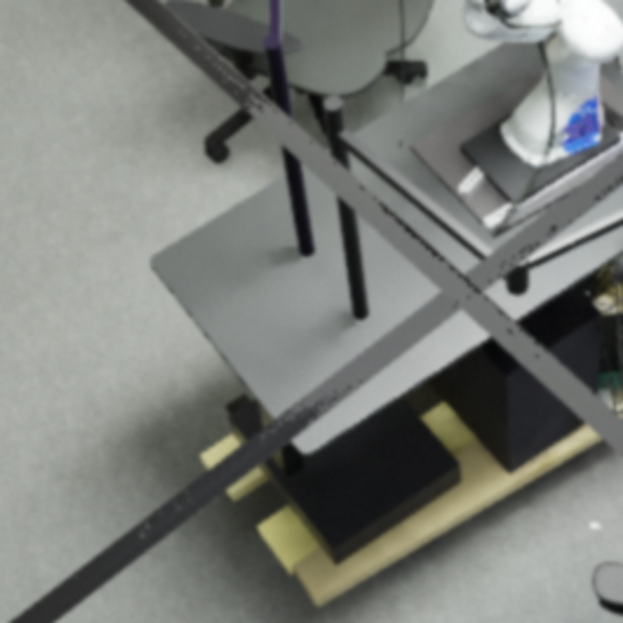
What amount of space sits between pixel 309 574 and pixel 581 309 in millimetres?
878

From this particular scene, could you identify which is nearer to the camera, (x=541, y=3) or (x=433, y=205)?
(x=433, y=205)

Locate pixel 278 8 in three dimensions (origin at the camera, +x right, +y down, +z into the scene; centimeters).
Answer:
(-6.3, -57.6, 365.1)

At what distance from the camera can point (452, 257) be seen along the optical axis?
158.88 inches

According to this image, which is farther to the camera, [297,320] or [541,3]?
[297,320]

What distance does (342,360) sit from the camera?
3923 millimetres

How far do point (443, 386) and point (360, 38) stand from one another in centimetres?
91.5

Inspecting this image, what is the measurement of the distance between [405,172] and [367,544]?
88.0cm

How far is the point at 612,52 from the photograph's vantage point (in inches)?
149.30

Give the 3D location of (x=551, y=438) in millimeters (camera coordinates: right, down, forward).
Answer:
(559, 296, 4487)

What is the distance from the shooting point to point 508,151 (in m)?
4.10

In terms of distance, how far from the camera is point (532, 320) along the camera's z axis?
4.18 m

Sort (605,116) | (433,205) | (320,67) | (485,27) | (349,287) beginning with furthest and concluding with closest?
(320,67) > (605,116) > (349,287) > (485,27) > (433,205)

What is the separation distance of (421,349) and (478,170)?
439mm

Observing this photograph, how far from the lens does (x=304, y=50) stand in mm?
4812

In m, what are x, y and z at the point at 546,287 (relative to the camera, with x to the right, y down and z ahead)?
(0.484, -0.048, 3.972)

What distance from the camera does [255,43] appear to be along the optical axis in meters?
4.63

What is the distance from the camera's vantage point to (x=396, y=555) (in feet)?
14.51

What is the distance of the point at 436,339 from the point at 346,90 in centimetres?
101.9

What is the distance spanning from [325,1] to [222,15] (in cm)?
33.1

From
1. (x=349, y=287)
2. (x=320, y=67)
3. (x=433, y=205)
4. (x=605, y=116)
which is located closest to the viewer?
(x=433, y=205)

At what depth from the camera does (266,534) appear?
4472 mm

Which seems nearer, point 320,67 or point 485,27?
point 485,27
